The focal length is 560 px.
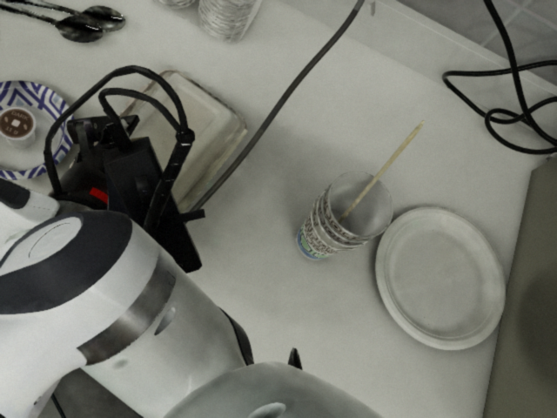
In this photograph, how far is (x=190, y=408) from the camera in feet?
0.594

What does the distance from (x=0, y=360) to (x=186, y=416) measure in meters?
0.217

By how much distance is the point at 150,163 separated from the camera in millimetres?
439

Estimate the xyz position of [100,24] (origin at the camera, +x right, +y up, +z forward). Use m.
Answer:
(-0.280, 0.290, 0.874)

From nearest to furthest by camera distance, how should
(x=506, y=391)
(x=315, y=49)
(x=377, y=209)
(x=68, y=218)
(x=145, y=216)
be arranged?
(x=68, y=218), (x=145, y=216), (x=377, y=209), (x=506, y=391), (x=315, y=49)

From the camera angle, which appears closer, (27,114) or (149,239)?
(149,239)

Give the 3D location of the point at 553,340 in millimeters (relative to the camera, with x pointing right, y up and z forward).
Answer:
(377, -180, 759)

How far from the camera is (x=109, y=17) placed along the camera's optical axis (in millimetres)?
878

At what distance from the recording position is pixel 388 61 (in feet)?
3.304

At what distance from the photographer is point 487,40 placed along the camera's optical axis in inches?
36.15

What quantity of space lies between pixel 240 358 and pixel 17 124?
1.710ft

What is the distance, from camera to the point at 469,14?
88.7 cm

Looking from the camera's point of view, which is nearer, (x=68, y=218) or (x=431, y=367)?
(x=68, y=218)

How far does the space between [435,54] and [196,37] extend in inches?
16.16

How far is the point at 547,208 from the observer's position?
0.908 m

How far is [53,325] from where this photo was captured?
334 mm

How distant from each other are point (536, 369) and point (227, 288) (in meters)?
0.444
